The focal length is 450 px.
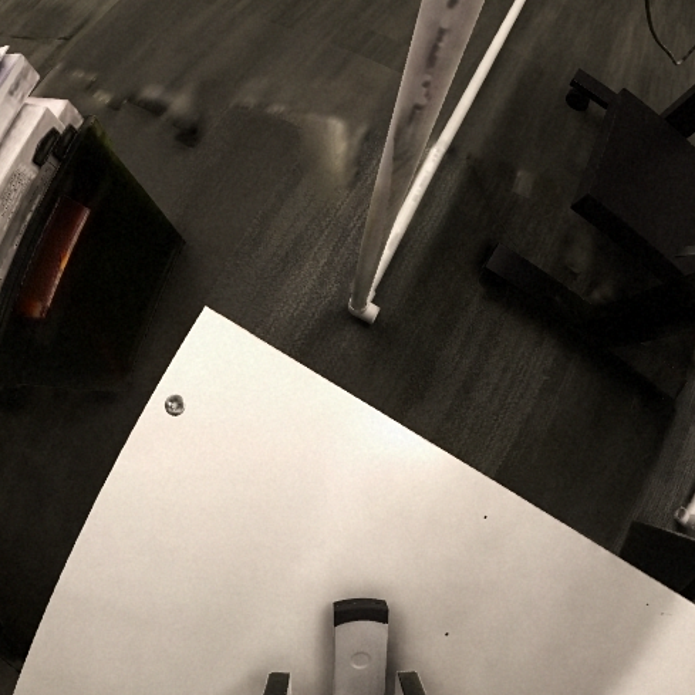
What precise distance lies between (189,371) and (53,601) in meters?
0.105

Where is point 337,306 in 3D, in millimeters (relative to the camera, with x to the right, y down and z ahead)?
(-22, -92, 1004)

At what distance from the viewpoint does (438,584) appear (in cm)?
13.4

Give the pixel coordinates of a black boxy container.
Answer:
(77, 294)

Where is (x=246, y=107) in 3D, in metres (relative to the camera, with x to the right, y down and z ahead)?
(-0.259, -0.640, 1.058)

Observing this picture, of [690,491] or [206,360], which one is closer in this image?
[206,360]

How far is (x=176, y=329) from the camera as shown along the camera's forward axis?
0.977 m

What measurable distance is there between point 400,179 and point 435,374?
0.670 metres

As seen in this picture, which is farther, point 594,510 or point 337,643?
point 594,510

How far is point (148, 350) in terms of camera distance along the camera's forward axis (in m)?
0.967

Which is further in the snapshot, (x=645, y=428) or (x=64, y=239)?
(x=645, y=428)

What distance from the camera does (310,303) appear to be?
1001mm

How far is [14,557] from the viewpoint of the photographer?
875 millimetres

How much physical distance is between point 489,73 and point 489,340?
806mm

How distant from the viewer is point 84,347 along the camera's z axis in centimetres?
70.8

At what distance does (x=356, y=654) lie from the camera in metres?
0.120

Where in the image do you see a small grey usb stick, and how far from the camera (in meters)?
(356, 664), 0.119 meters

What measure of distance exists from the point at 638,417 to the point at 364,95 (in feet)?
3.674

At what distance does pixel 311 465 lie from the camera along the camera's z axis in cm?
13.6
